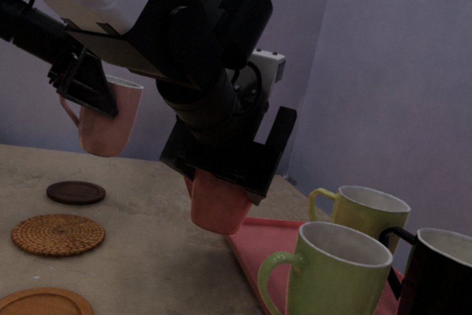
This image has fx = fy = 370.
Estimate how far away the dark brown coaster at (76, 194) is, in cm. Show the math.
Real size: about 9.0 cm
Edges: (46, 193), (105, 193)
Size in pixels = 105 - 46 = 59 px
Distance = focal length * real size / size in pixels = 370 * 9.0 / 59 = 56.4 cm
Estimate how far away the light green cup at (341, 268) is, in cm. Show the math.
Real size: about 10.6 cm
Edges: (259, 268), (390, 268)
Size in pixels = 390 - 259 = 131 px
Distance = focal length * real size / size in pixels = 370 * 10.6 / 131 = 29.9 cm
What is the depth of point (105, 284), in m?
0.387
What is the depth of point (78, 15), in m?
0.214
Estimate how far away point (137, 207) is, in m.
0.593
